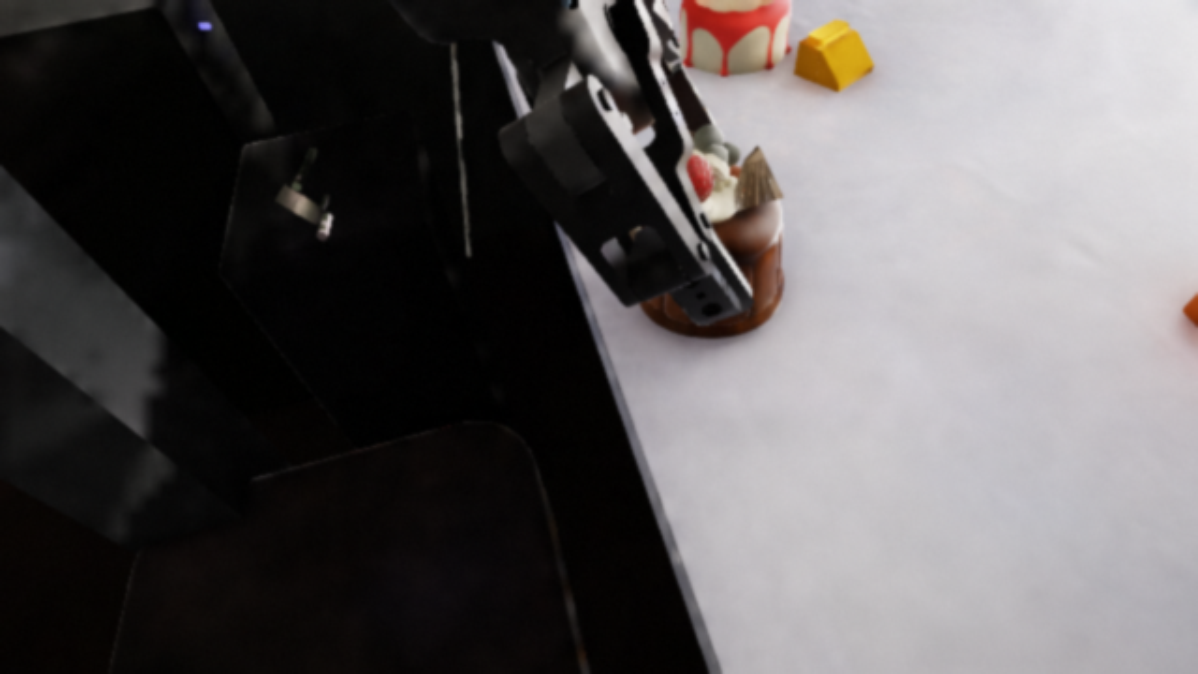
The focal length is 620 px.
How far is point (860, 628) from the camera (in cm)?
17.7
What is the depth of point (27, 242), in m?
0.548
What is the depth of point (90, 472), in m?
0.650
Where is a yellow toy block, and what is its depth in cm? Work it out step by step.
Location: (837, 47)
Edge pixels: (814, 32), (846, 87)
Size in the image = √((846 − 814)² + (87 − 32)²) = 64 px
Physical size ≈ 3.6 cm
Distance from the camera = focal length × physical size / size in the image = 620 × 3.6 / 64 = 34.9 cm
